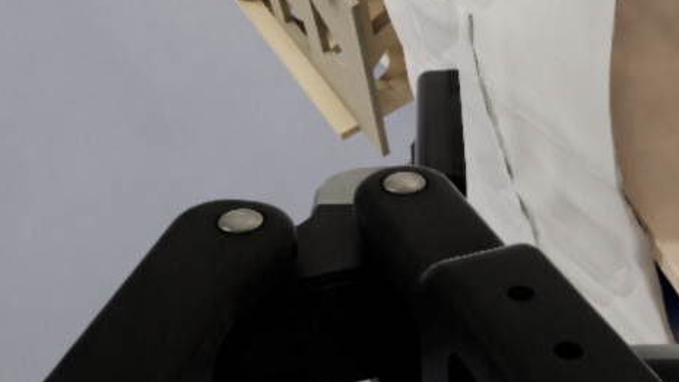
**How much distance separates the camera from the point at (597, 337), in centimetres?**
About 9 centimetres from the camera.

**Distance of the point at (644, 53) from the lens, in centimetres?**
The camera is 24 centimetres from the point at (644, 53).

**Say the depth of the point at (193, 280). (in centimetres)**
That's 11 centimetres.

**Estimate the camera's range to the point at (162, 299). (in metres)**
Roughly 0.11 metres from the viewpoint.

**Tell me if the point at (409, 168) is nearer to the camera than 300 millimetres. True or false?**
True.

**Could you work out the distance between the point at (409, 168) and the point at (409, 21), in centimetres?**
It's about 17 centimetres.

